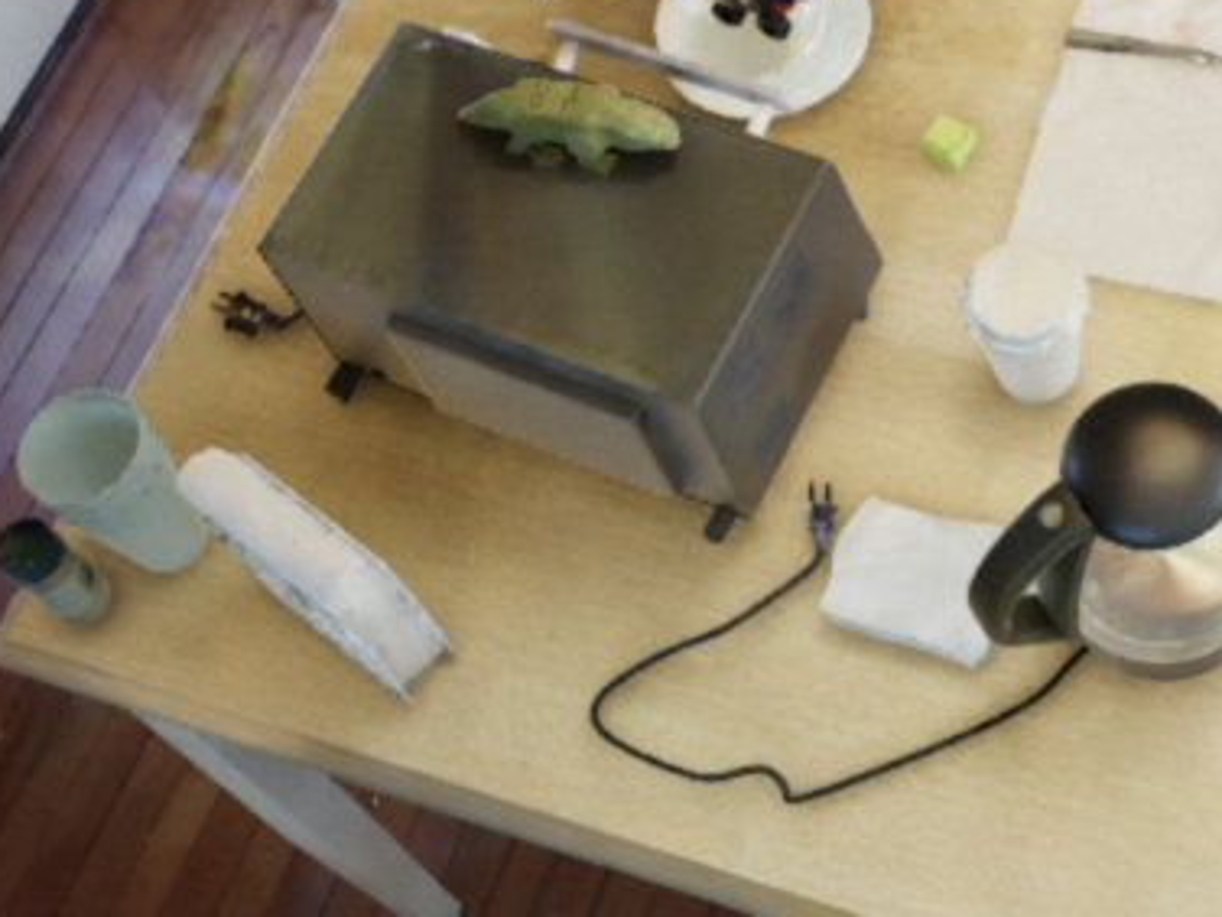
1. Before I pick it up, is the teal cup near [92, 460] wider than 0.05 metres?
yes
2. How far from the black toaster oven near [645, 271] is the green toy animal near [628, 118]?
0.10 metres
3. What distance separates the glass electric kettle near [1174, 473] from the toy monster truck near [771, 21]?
0.55 metres
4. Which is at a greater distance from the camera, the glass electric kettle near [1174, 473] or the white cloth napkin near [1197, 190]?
the white cloth napkin
